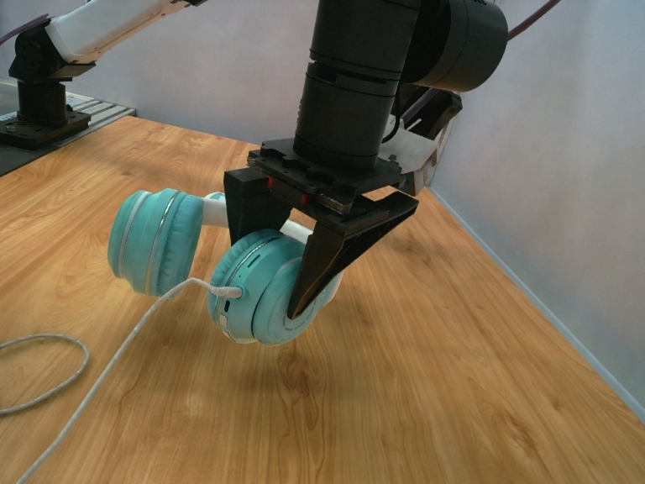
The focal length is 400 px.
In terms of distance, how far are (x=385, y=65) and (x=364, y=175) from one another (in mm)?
63

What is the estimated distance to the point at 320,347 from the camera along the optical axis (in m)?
0.365

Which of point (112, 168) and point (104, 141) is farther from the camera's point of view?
point (104, 141)

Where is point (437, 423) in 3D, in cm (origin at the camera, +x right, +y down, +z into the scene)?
(9.1, 14.4, 31.9)

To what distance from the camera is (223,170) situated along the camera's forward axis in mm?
727

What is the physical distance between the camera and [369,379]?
34.4 centimetres

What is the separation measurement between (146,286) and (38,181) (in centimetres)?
35.2

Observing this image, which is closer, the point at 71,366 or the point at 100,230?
the point at 71,366

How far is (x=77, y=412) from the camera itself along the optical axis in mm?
192

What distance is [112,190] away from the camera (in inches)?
21.36

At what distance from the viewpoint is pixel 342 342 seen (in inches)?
14.93

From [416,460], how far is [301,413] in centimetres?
8.7

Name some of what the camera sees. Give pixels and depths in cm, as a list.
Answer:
- white headphone cable (90, 395): 19.8 cm

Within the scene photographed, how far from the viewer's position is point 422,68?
25.1 centimetres

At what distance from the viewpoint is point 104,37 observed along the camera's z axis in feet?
1.853

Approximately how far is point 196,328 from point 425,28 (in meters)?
0.284

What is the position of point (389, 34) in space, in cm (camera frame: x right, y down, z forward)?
(3.6, -11.0, 21.5)

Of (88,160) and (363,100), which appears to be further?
(88,160)
